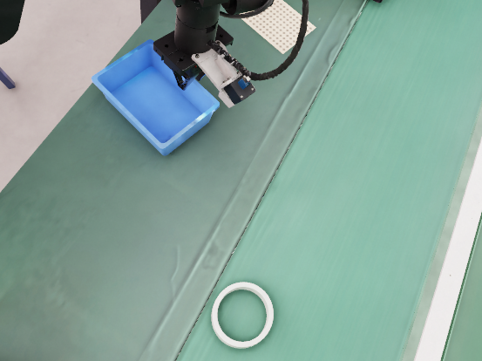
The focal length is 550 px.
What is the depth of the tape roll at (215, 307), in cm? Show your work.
Physical size ≈ 8.7 cm
Opposite edges: (219, 338), (265, 292)
Size in pixels = √((265 - 219)² + (338 - 292)²) = 65 px
Distance = focal length × physical size / size in pixels = 550 × 8.7 / 65 = 73.6 cm
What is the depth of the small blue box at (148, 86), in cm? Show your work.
Physical size ≈ 17.2 cm
Opposite edges: (120, 58), (195, 132)
Size in pixels = √((195 - 120)² + (132 - 58)²) = 105 px
Distance = focal length × physical size / size in pixels = 550 × 17.2 / 105 = 90.1 cm
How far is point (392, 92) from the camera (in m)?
1.022
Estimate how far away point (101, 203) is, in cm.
81.5
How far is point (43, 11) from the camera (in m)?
1.795
